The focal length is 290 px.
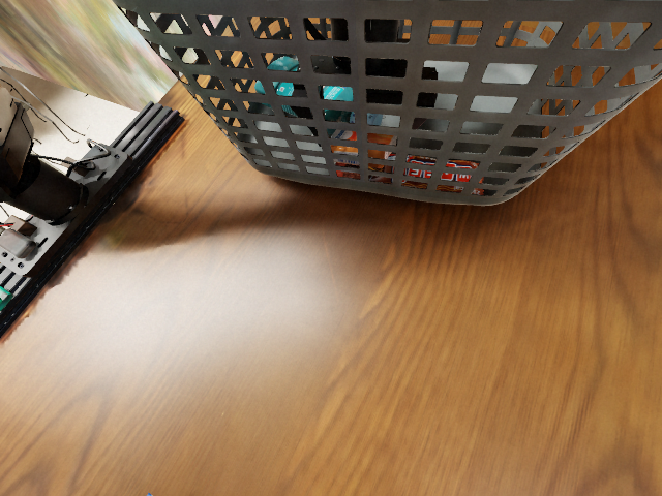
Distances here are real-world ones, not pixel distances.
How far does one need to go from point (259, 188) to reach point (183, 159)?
0.139 m

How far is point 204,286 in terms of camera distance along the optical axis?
1.139 feet

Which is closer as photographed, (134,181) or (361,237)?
(361,237)

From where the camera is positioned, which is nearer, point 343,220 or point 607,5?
point 607,5

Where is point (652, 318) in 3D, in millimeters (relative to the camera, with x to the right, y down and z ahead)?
(313, 69, 278)

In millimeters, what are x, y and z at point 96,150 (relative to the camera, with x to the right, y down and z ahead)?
(-342, -143, 417)

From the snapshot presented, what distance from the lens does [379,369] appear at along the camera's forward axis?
289 mm

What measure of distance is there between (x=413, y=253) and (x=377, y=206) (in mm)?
76

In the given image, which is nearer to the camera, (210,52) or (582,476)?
(210,52)

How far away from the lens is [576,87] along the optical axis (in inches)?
6.56

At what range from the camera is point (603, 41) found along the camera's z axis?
0.247 meters

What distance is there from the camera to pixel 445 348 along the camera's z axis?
0.950ft

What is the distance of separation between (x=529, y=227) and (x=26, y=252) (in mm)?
603

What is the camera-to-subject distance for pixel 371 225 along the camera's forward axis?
352mm

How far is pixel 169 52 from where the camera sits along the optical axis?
0.215 m

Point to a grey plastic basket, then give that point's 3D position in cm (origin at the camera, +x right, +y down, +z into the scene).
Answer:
(509,120), at (12.4, -8.9, 19.8)

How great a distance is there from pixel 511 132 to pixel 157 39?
26.6cm

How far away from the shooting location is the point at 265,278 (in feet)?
1.122
